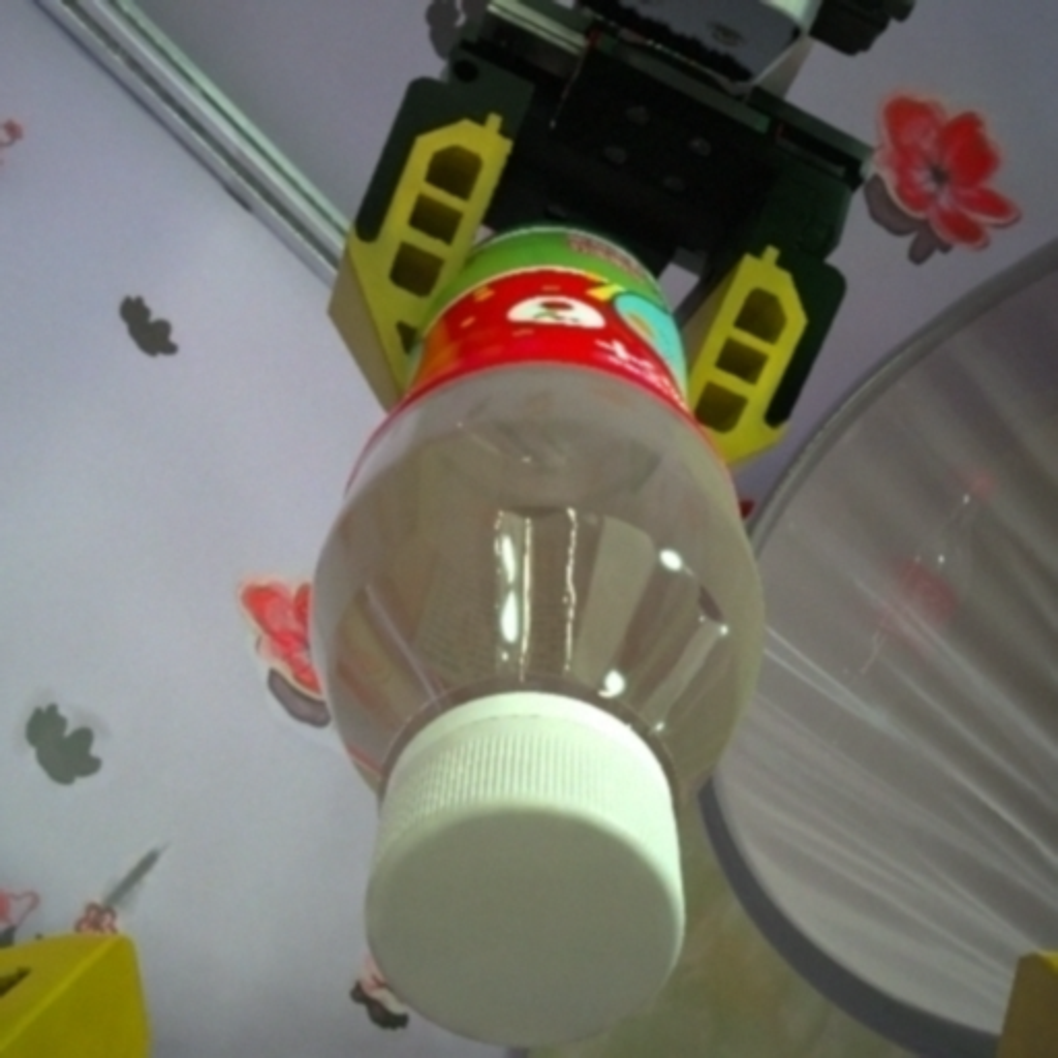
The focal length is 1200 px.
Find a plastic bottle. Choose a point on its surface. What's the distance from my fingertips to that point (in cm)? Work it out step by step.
Where the fingertips would meet: at (574, 996), depth ≈ 9.5 cm
Plastic bottle: at (445, 596), depth ≈ 13.4 cm
Forward = object depth − fingertip depth = 13.4 − 9.5 = 3.9 cm
Right of the fingertips ≈ -1.3 cm
Down from the fingertips ≈ -3.0 cm
Distance = √(forward² + right² + down²) = √(3.9² + (-1.3)² + (-3.0)²) = 5.1 cm
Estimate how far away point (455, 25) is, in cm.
76.0
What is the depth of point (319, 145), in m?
0.836
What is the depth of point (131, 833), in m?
0.605
